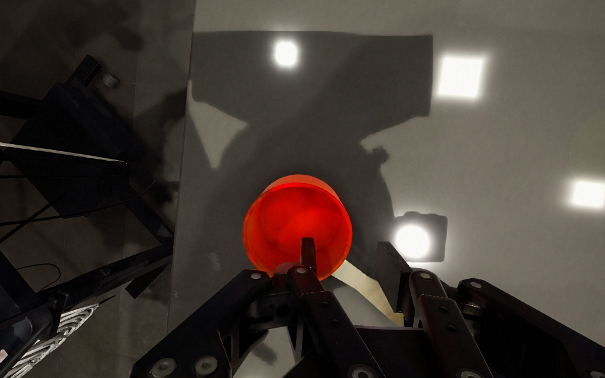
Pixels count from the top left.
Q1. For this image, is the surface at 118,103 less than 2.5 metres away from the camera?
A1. Yes.

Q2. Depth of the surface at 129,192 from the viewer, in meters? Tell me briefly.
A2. Around 1.127 metres.

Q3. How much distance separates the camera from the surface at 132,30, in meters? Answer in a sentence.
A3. It's roughly 1.197 metres from the lens.

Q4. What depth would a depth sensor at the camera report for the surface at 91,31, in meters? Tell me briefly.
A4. Roughly 1.227 metres.

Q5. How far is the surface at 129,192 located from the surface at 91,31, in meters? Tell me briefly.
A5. Just about 0.729 metres.

